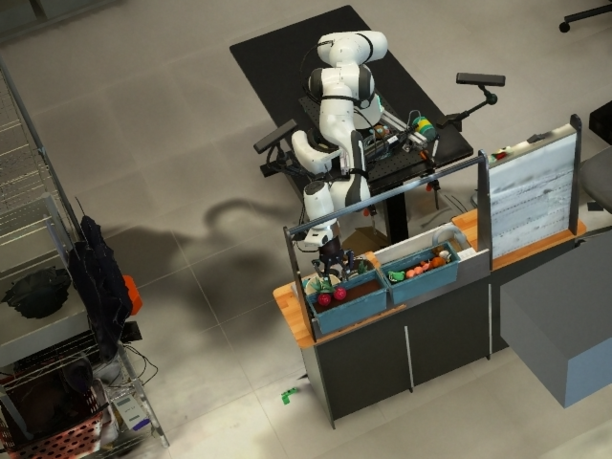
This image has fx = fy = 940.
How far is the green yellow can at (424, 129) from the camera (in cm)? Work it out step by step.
Actual span ≈ 10.0 cm
Edge pixels: (415, 119), (433, 138)
Apparent span = √((433 − 415)² + (138 − 119)²) = 26 px
Depth = focal length × actual span ÷ apparent span = 940 × 10.0 ÷ 26 = 361.5 cm
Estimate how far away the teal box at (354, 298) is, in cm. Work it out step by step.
Actual span ≈ 26.4 cm
Edge pixels: (313, 315), (387, 285)
Apparent span = √((387 − 313)² + (315 − 285)²) = 80 px
Depth = focal length × actual span ÷ apparent span = 940 × 26.4 ÷ 80 = 310.2 cm
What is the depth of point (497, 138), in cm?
462.6
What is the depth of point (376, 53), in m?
3.366
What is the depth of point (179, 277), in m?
4.291
